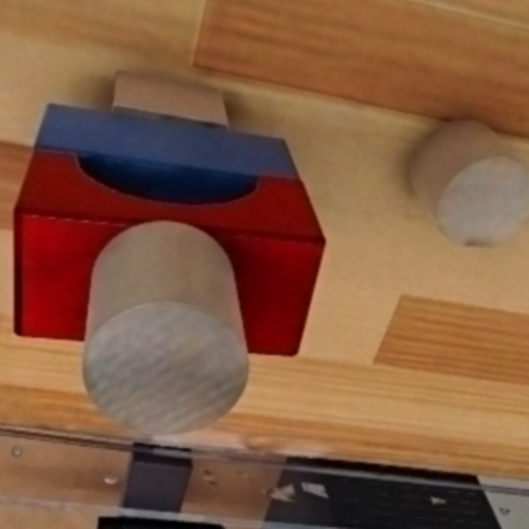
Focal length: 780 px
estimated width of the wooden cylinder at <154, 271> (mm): 26
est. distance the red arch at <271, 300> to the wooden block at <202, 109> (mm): 69
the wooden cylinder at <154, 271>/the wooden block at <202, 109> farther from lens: wooden block
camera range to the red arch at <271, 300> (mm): 161
